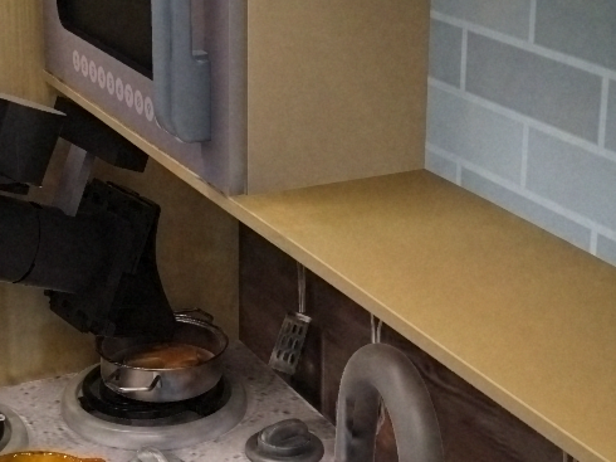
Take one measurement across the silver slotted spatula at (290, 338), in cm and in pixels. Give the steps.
Physical span ≈ 4.3 cm
Opposite edges: (280, 371), (299, 313)
Span in the image = √((299 − 280)² + (371 − 313)²) = 61 px
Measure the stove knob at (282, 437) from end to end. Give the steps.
Physical span ≈ 3.6 cm
Opposite edges: (258, 437), (311, 437)
Span in the image = 311 − 258 = 53 px
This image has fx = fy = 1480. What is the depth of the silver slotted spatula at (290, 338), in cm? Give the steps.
Distance from the camera = focal length × physical span / span in the image = 1480 × 4.3 / 61 = 104.3 cm
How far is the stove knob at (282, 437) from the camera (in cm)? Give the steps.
Distance from the camera = focal length × physical span / span in the image = 1480 × 3.6 / 53 = 100.5 cm
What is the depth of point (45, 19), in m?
1.034
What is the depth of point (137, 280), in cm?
105.9
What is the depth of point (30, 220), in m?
0.975
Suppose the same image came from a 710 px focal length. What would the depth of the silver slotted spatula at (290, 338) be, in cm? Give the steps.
Distance from the camera = focal length × physical span / span in the image = 710 × 4.3 / 61 = 50.0 cm
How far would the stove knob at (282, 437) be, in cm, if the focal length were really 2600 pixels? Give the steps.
Distance from the camera = focal length × physical span / span in the image = 2600 × 3.6 / 53 = 176.6 cm
